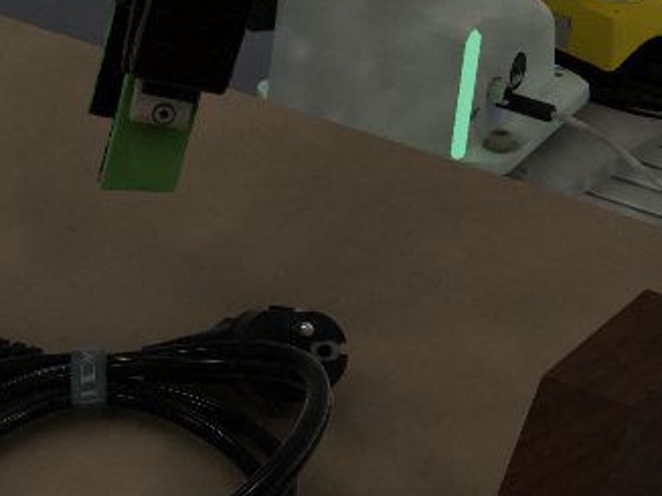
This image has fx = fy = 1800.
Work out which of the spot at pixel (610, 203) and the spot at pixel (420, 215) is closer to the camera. spot at pixel (420, 215)
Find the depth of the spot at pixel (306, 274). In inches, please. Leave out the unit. 26.7
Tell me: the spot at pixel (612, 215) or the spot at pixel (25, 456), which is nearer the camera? spot at pixel (25, 456)
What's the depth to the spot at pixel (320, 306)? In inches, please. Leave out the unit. 25.8
